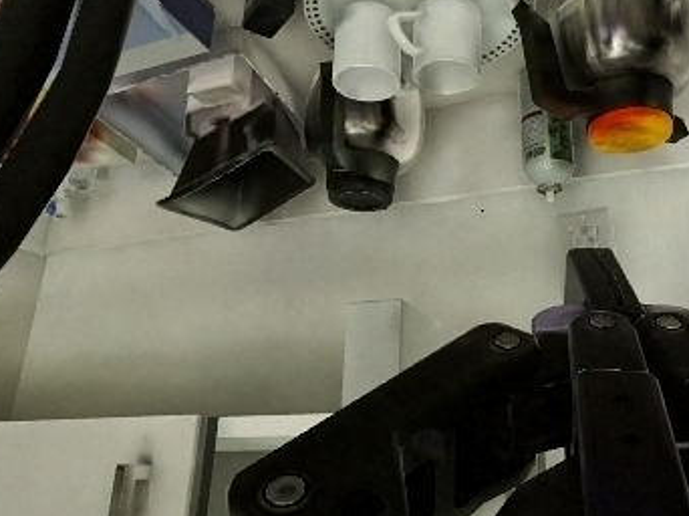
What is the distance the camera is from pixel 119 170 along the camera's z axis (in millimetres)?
1297

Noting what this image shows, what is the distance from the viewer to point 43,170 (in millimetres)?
67

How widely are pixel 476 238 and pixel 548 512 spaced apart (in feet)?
2.828

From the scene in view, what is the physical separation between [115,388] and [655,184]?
2.911 feet

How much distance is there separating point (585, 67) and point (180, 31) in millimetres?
449

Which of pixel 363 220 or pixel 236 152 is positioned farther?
pixel 363 220

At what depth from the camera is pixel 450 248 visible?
3.098 feet

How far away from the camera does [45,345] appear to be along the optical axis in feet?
4.182

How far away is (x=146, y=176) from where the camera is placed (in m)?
1.260

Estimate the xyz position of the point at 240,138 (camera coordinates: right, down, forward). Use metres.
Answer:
(-0.128, -0.160, 0.906)

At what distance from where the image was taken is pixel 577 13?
0.667m

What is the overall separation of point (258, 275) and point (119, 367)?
0.924ft

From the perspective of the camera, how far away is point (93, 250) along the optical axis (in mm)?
1291

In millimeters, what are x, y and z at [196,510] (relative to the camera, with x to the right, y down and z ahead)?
(-123, 220, 637)

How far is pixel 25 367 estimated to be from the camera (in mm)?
1281
